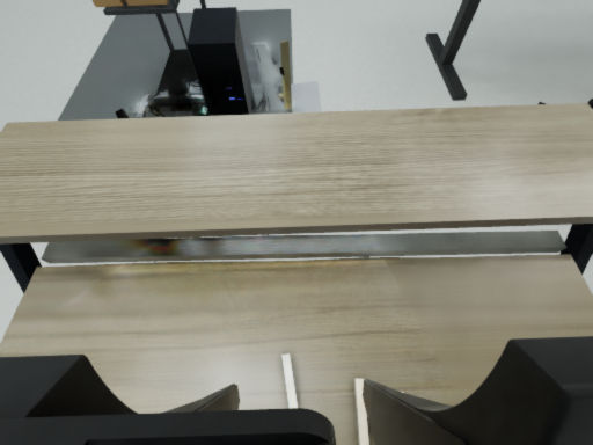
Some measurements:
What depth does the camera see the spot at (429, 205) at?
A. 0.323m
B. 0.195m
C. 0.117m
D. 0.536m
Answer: A.
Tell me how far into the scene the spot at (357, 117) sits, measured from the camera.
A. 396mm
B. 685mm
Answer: A.
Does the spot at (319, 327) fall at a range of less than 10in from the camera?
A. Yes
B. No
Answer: B.
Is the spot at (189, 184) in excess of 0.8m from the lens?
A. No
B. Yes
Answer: A.
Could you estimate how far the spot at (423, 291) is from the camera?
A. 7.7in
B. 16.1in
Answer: B.
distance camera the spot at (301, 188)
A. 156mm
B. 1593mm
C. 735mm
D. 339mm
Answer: D.
